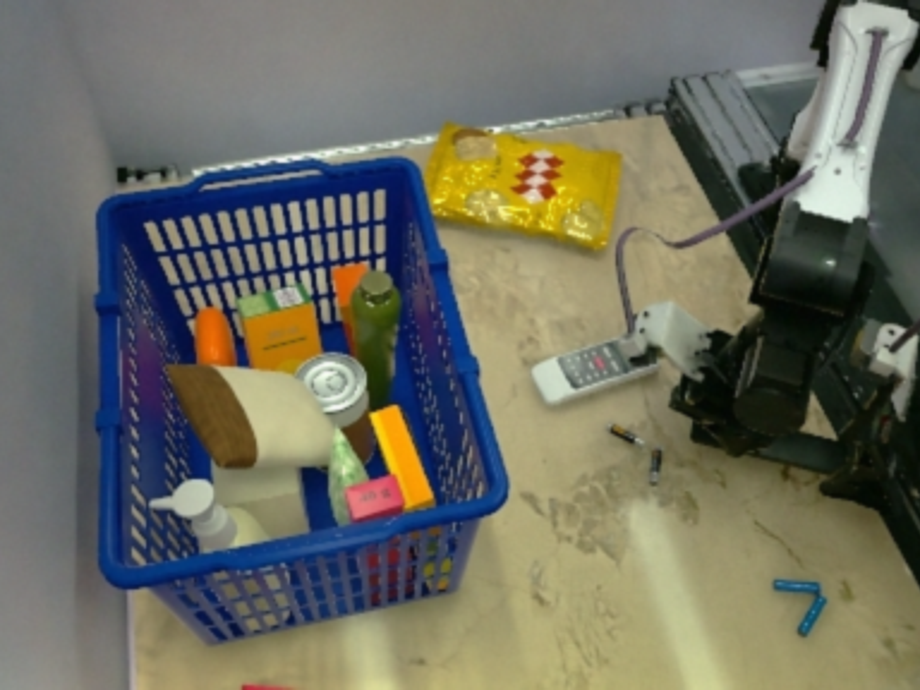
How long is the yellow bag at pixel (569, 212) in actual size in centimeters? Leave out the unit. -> 23.4
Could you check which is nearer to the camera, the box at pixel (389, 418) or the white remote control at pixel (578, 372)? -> box
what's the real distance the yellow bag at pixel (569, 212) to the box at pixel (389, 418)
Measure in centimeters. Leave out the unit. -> 44.1
